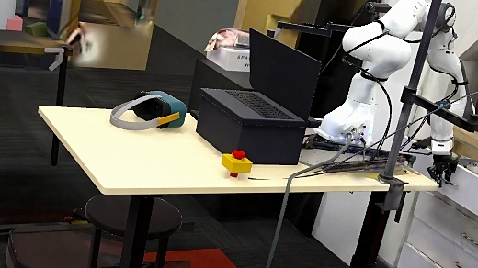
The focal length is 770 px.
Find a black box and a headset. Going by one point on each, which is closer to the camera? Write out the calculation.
Black box: pixel (256, 149), depth: about 242.2 cm
Headset: pixel (159, 107), depth: about 266.7 cm
Compare the depths: 242.2 < 266.7
Closer: black box
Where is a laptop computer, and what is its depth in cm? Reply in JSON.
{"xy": [291, 75], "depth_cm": 253.2}
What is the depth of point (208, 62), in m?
4.327
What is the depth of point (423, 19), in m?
2.855
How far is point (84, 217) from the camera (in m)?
3.864
